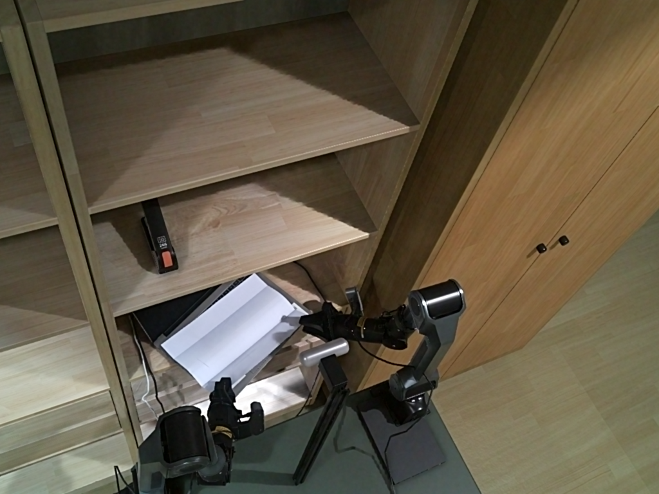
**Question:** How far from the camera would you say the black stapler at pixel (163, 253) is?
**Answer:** 1.31 meters

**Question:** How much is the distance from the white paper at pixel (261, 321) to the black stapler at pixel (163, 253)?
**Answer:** 0.41 meters

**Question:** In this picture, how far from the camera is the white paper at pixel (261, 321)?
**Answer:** 1.66 meters

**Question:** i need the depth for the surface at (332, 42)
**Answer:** 1.27 meters

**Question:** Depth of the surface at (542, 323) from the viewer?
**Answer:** 2.44 meters

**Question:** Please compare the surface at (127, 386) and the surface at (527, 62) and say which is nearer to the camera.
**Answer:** The surface at (527, 62)

